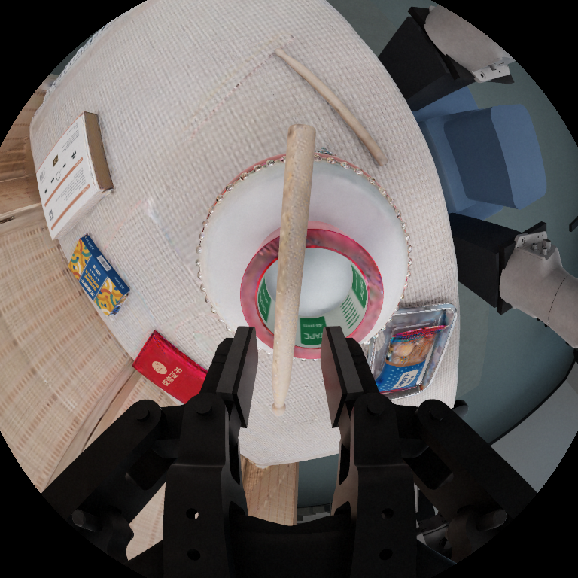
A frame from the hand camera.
- sensor-to-red certificate booklet at x=186, y=375 distance: 16 in
- sensor-to-point at x=137, y=365 distance: 16 in
- sensor-to-point at x=322, y=180 distance: 6 in
